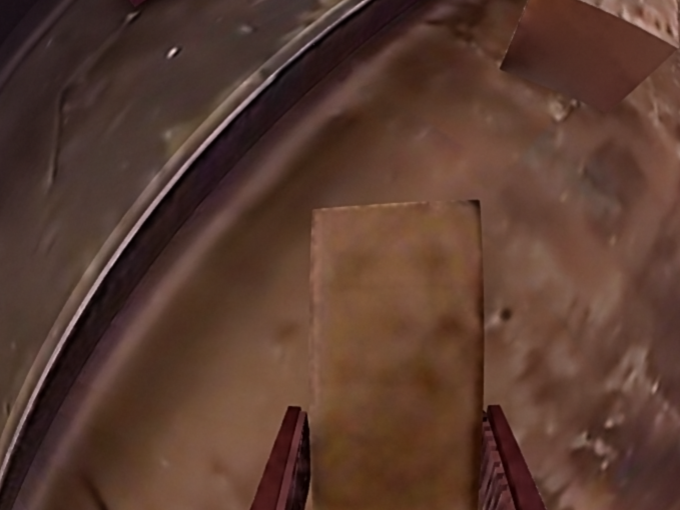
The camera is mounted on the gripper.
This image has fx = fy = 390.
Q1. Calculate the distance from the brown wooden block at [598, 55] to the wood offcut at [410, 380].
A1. Approximately 17.0 centimetres

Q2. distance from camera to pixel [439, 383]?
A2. Approximately 10.3 centimetres

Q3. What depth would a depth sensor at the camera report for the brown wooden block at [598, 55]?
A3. Approximately 14.0 centimetres

